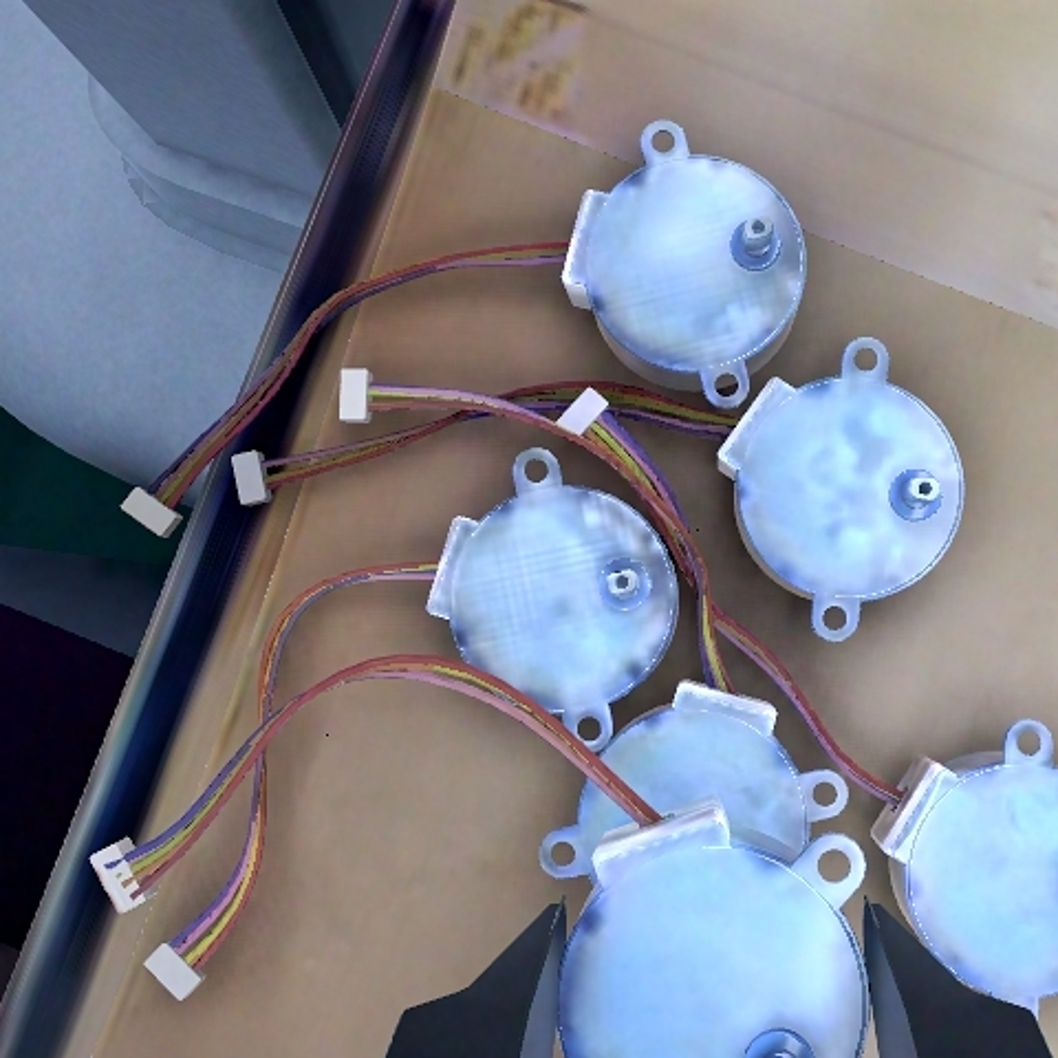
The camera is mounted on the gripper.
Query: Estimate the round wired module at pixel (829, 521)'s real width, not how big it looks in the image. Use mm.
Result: roughly 38 mm
